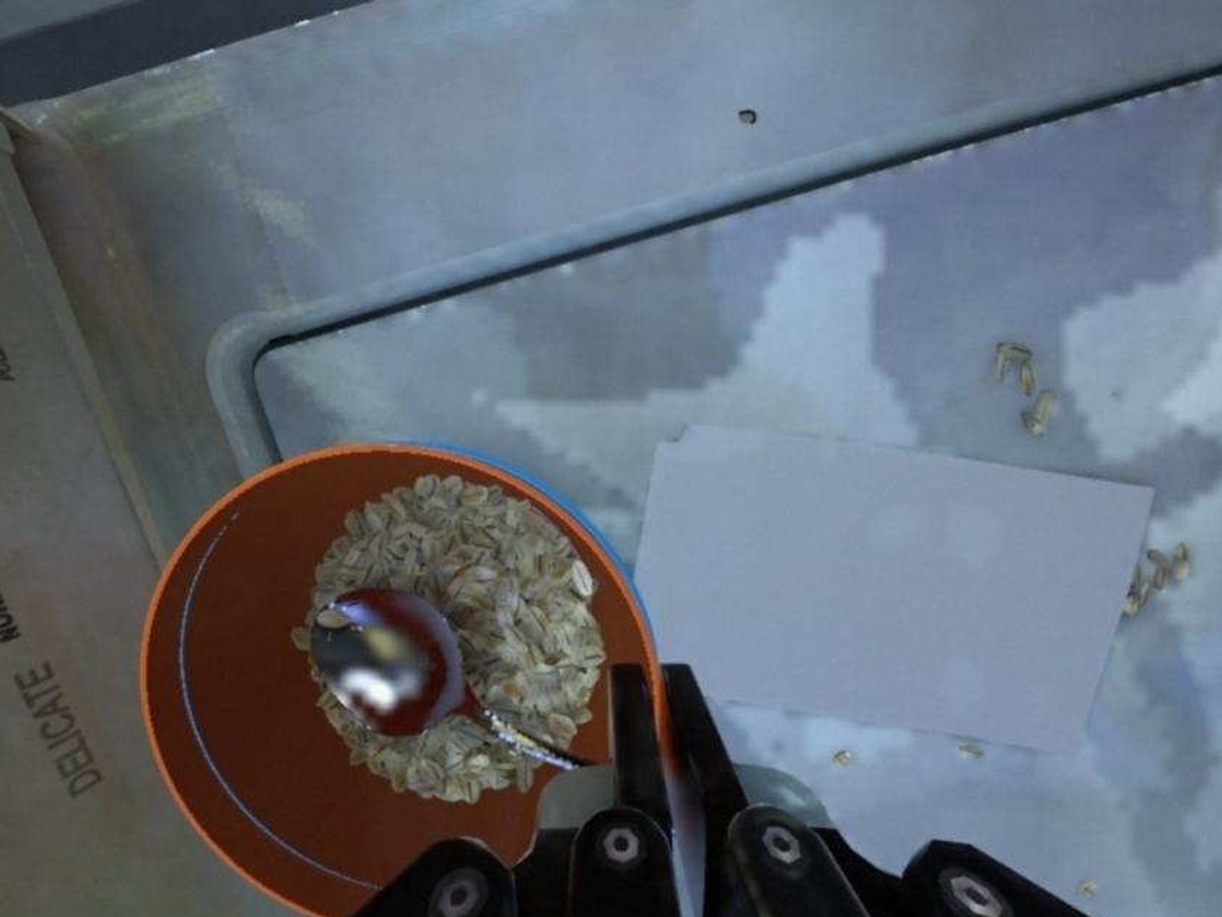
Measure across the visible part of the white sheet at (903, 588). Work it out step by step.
Physical size ≈ 16.6 cm
Edges: (638, 546), (1117, 622)
Apparent size = √((1117 − 638)² + (622 − 546)²) = 485 px
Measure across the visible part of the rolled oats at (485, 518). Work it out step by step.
Physical size ≈ 2.1 cm
Edges: (459, 509), (521, 531)
Apparent size = √((521 − 459)² + (531 − 509)²) = 66 px
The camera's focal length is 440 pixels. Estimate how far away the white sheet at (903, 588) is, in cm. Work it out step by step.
Distance = focal length × physical size ÷ apparent size = 440 × 16.6 ÷ 485 = 15.1 cm
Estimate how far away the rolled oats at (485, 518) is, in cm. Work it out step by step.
Distance = focal length × physical size ÷ apparent size = 440 × 2.1 ÷ 66 = 14.0 cm
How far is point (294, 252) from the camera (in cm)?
14.3
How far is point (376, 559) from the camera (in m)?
0.138
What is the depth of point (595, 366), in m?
0.148
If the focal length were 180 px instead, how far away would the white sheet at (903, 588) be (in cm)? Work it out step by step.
Distance = focal length × physical size ÷ apparent size = 180 × 16.6 ÷ 485 = 6.2 cm
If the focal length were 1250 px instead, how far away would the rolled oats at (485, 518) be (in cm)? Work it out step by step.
Distance = focal length × physical size ÷ apparent size = 1250 × 2.1 ÷ 66 = 39.8 cm
